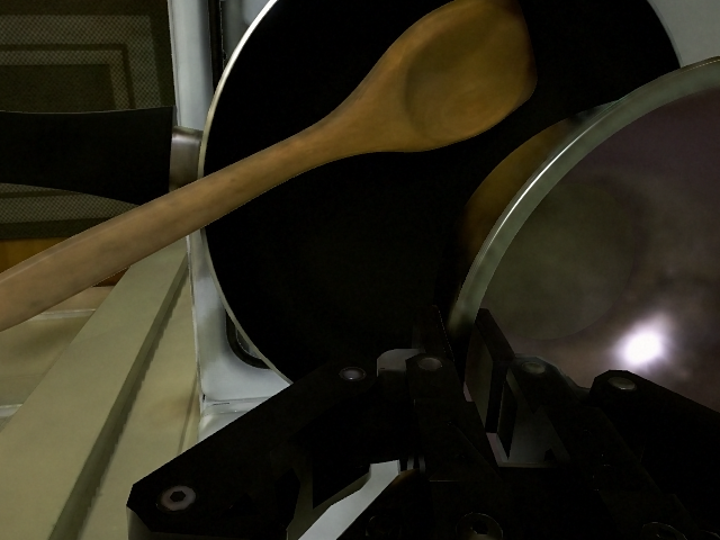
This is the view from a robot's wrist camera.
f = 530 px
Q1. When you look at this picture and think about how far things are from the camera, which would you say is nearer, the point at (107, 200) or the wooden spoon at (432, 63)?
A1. the wooden spoon at (432, 63)

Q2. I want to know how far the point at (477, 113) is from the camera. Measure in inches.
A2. ~11.4in

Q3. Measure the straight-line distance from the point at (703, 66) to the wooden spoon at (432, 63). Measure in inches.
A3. ~6.1in

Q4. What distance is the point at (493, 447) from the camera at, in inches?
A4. ~8.4in

